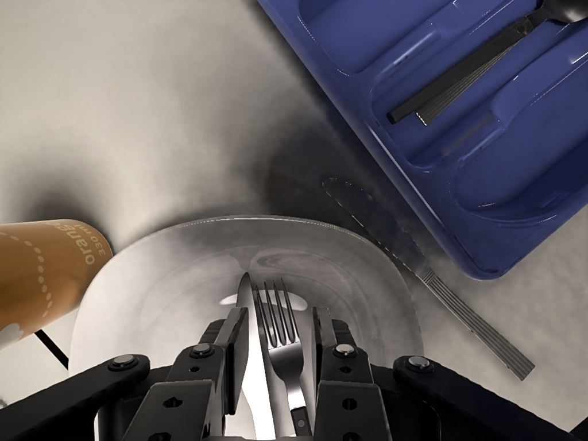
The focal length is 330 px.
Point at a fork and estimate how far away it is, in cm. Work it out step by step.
Location: (293, 358)
Edge pixels: (271, 362), (303, 355)
Span in the image = √((303 - 271)² + (362 - 355)²) = 33 px
Physical span ≈ 2.2 cm
Depth = focal length · physical span / span in the image = 330 · 2.2 / 33 = 22.0 cm
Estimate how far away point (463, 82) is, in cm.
23.0
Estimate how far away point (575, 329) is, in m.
0.253
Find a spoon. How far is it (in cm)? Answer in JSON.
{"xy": [574, 12], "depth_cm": 23.0}
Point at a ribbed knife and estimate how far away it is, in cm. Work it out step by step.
Location: (414, 262)
Edge pixels: (332, 178), (531, 371)
Span in the image = √((531 - 332)² + (371 - 178)²) = 277 px
Physical span ≈ 20.8 cm
Depth = focal length · physical span / span in the image = 330 · 20.8 / 277 = 24.8 cm
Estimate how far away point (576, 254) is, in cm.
25.0
